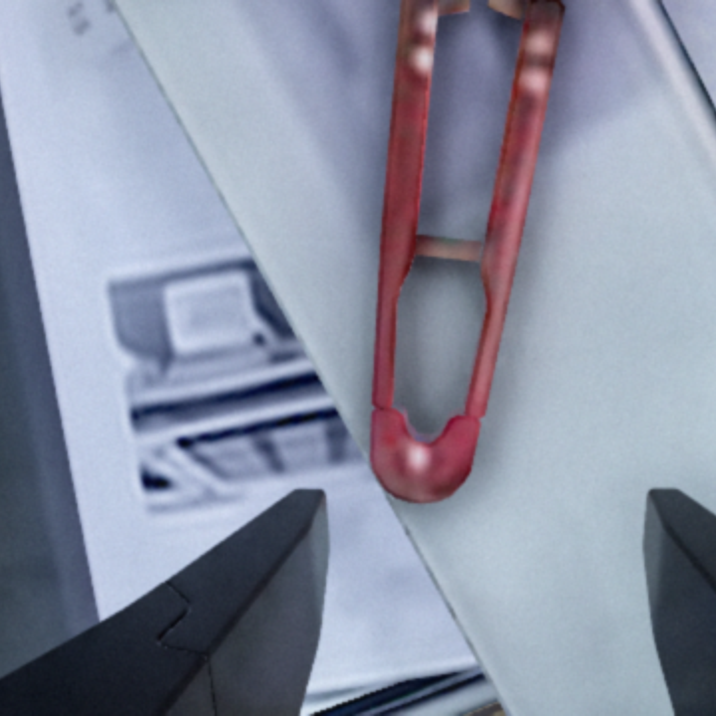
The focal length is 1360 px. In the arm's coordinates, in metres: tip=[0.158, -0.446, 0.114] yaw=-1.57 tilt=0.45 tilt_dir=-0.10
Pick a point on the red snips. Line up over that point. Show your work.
Red snips: pixel (420, 458)
Going straight down, the gripper lands at: (475, 467)
Gap right in the picture ~ -0.009 m
Gap up in the picture ~ 0.004 m
Picture right, in the arm's axes = (cos(yaw), sin(yaw)) = (cos(-1.57), sin(-1.57)) = (0.001, -1.000)
Picture up, in the arm's axes = (-sin(yaw), cos(yaw)) = (1.000, 0.001)
Move = gap right * picture right + gap up * picture up = -0.009 * (0.001, -1.000) + 0.004 * (1.000, 0.001) = (0.004, 0.009) m
New position = tip + move = (0.158, -0.446) + (0.004, 0.009) = (0.162, -0.437) m
Length of the move = sqrt(0.004**2 + 0.009**2) = 0.010 m
Lined up already (within 0.02 m)? 0.010 < 0.02, so yes
